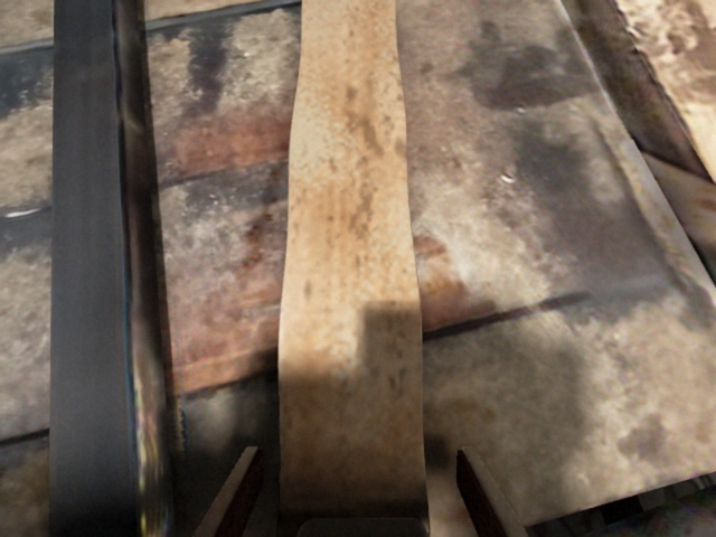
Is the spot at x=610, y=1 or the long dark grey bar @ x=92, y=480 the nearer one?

the long dark grey bar @ x=92, y=480

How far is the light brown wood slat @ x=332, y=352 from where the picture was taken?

0.116 m

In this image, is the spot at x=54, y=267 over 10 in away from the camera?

no

